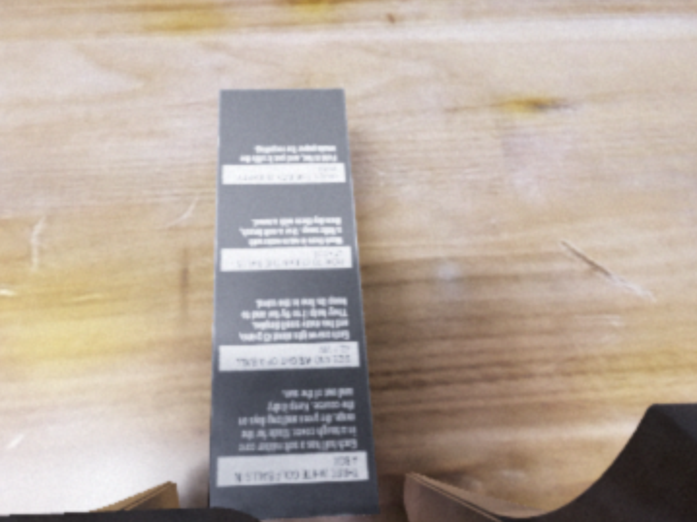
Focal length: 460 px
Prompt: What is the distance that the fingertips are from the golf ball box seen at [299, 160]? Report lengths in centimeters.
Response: 10.6 centimeters from the fingertips.

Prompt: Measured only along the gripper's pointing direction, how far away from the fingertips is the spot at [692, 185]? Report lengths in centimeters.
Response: That'd be 8.0 centimeters.

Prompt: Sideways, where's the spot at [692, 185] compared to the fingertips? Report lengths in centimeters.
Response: That's 17.3 centimeters right.

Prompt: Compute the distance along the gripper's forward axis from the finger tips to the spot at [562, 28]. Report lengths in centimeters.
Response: Looks like 13.5 centimeters.

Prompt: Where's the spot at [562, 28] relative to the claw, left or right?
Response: Looks like right.

